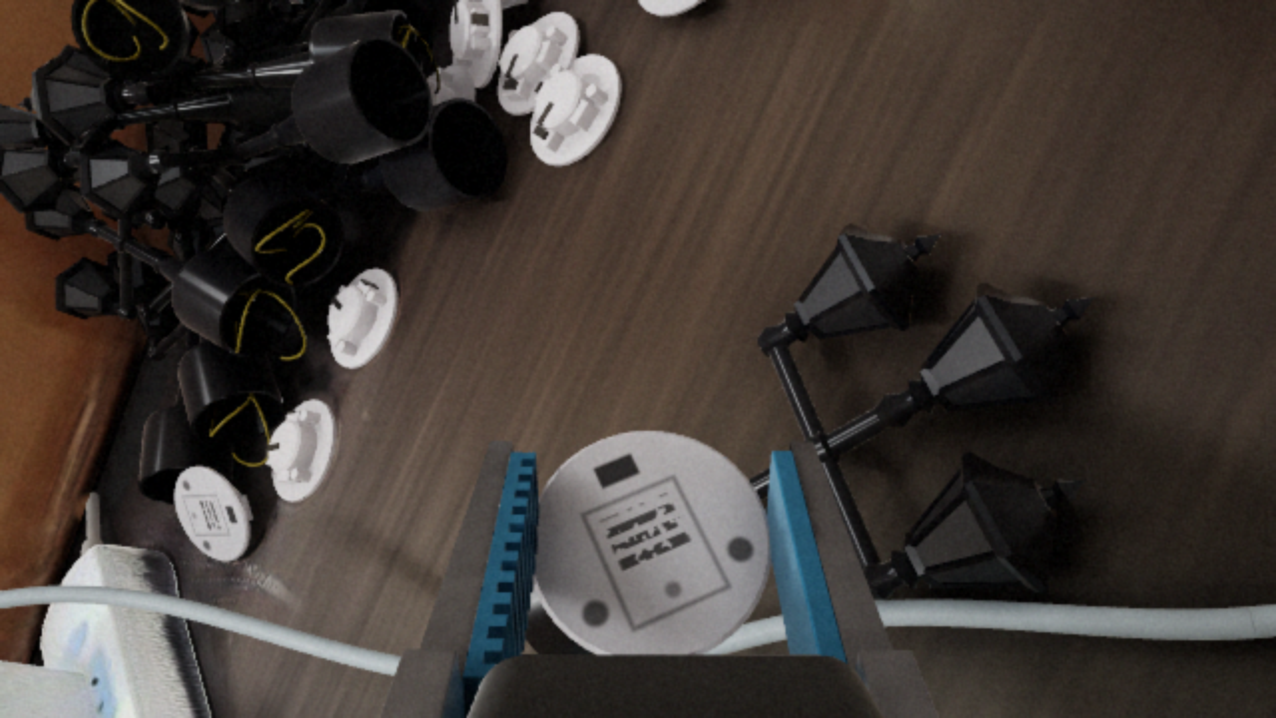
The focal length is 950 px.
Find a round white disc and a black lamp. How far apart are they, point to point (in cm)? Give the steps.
Round white disc: pixel (672, 521), depth: about 15.2 cm
Black lamp: pixel (981, 547), depth: about 17.0 cm
Gap across the image: about 5.7 cm
Depth gap = 17.0 - 15.2 = 1.8 cm
Total distance = sqrt(gap across the image^2 + depth gap^2) = sqrt(5.7^2 + 1.8^2) = 6.0 cm
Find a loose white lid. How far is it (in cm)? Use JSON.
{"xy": [567, 116], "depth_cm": 30.0}
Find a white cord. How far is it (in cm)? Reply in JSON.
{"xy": [926, 611], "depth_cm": 18.2}
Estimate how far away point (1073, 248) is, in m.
0.198
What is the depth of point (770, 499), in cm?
15.0
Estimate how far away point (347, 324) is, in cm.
34.6
